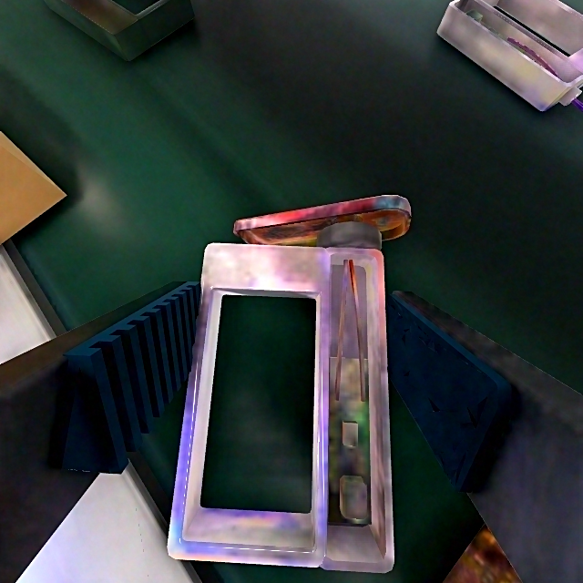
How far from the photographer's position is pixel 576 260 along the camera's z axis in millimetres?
108

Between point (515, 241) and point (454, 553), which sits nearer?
point (454, 553)

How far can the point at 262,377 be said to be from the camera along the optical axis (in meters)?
0.093

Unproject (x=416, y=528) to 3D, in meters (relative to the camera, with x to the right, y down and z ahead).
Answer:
(0.044, 0.083, 0.080)

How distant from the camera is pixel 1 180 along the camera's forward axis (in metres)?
0.089

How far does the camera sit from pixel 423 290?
0.340 ft

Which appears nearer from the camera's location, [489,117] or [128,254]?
[128,254]

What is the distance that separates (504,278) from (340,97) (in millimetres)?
132

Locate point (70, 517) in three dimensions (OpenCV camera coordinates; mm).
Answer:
(-72, 74, 75)

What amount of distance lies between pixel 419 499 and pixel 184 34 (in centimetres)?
27.9

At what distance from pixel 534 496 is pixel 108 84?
0.233 m

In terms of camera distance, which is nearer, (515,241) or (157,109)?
(515,241)

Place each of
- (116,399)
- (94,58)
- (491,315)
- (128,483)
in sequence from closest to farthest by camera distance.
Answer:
(116,399) < (128,483) < (491,315) < (94,58)

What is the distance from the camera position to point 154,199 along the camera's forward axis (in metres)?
0.116

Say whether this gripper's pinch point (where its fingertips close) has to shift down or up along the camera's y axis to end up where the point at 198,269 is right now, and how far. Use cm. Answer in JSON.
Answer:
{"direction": "up", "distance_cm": 2.0}

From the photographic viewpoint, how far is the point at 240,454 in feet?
0.282

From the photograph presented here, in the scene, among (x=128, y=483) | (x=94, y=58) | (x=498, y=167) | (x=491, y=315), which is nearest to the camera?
(x=128, y=483)

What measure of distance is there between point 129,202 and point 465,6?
0.234m

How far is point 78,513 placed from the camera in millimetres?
75

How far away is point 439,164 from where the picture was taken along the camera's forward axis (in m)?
0.123

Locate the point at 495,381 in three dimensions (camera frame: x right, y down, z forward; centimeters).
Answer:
(2.9, 1.3, 3.3)

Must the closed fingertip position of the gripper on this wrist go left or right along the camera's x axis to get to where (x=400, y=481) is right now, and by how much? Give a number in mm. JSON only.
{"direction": "right", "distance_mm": 40}

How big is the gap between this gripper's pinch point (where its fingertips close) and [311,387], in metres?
0.035

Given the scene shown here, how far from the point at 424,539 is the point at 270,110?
206mm

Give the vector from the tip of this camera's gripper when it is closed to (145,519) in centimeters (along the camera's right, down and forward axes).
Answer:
(-4.7, 6.4, 0.0)

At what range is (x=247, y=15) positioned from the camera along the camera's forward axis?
15.6 cm

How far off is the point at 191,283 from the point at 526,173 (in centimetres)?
17.3
